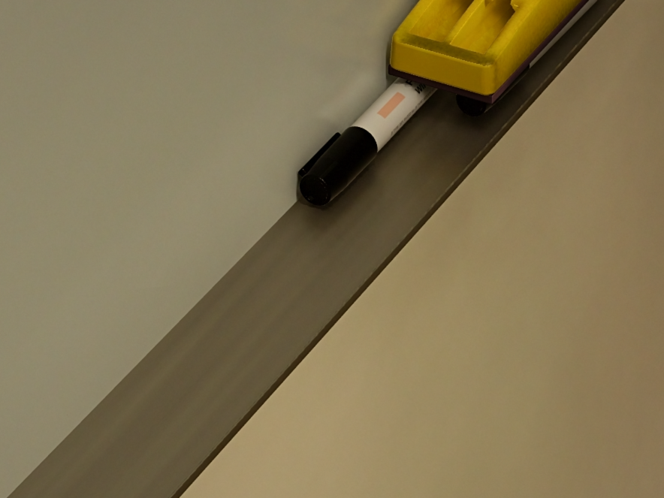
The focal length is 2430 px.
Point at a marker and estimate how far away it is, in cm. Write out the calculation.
Location: (402, 98)
Edge pixels: (380, 95), (407, 120)
Size in the image = sqrt((407 - 380)^2 + (120 - 95)^2) = 37 px
Actual size: about 1.6 cm
Distance from the camera = focal length * actual size / size in the image = 2430 * 1.6 / 37 = 105.1 cm
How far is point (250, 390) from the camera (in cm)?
94.2
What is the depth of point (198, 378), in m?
0.95
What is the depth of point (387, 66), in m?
1.09
